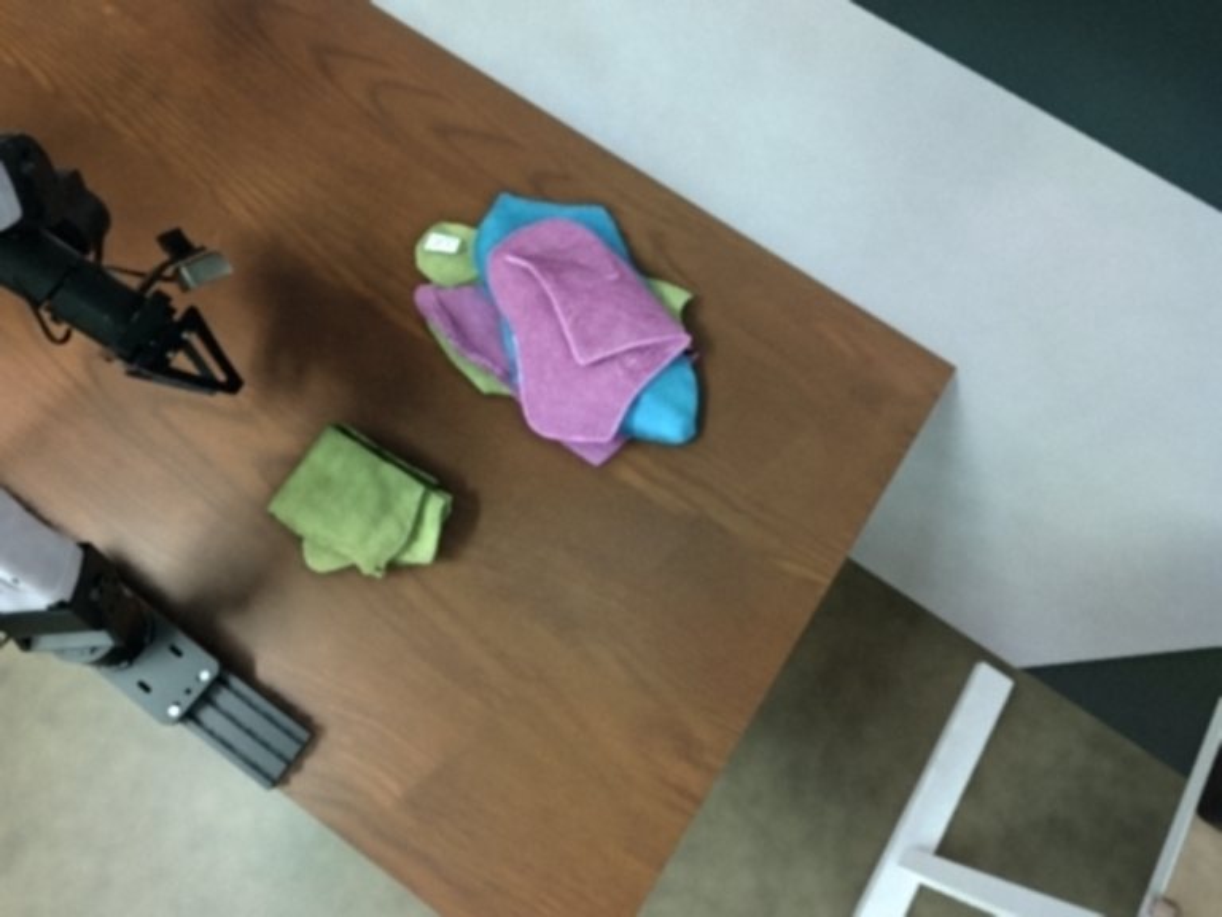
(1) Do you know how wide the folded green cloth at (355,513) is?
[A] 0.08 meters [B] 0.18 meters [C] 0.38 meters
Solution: B
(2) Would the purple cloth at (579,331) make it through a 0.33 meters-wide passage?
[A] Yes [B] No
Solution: A
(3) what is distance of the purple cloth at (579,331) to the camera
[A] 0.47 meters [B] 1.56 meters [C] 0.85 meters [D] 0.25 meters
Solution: C
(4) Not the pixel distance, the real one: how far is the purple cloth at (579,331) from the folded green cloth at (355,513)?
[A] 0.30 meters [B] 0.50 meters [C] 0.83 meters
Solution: A
